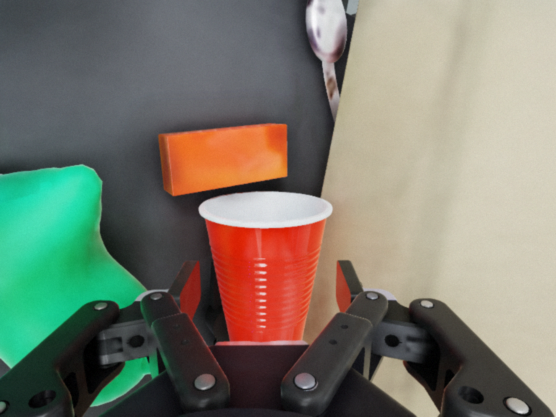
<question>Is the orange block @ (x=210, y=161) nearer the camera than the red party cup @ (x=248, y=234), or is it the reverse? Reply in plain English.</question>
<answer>Looks like the red party cup.</answer>
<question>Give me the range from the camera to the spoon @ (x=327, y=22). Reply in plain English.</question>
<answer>It's 9.1 in away.</answer>
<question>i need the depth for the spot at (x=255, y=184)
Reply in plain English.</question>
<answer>Close to 9.8 in.</answer>
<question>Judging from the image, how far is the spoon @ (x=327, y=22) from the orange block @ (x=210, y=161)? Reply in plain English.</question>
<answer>That's roughly 4.6 in.</answer>
